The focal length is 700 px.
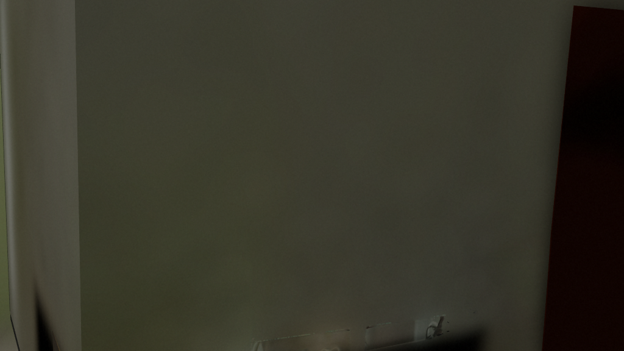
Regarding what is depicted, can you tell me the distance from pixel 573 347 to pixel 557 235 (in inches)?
23.93

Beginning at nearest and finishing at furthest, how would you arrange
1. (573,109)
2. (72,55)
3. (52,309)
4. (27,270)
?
1. (72,55)
2. (52,309)
3. (573,109)
4. (27,270)

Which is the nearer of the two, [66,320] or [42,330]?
[66,320]

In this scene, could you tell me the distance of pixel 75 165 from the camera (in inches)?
85.65

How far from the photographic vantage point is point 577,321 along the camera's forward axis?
3.342 m

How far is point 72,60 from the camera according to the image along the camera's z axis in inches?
83.56

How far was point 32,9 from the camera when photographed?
9.660ft

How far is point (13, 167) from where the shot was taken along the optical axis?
4147 mm

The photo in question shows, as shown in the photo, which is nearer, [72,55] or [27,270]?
[72,55]

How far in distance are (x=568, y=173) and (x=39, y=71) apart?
7.614 feet

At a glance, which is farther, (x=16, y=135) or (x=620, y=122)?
(x=16, y=135)

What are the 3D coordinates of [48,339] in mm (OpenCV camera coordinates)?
(-1136, 705, 3007)

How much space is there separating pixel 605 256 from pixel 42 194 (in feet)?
8.515

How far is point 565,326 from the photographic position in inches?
130.26

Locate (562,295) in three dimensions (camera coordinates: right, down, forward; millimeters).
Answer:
(1171, 559, 3258)

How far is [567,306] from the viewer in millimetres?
3290

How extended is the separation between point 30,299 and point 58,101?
63.28 inches

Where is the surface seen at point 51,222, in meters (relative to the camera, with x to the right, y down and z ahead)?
(-1.021, 0.183, 2.736)

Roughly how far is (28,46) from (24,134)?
0.541 meters

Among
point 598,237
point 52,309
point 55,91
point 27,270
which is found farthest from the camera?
point 27,270

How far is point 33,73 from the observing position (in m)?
3.015

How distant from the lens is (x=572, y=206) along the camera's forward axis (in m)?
3.182

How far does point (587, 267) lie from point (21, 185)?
2.919m
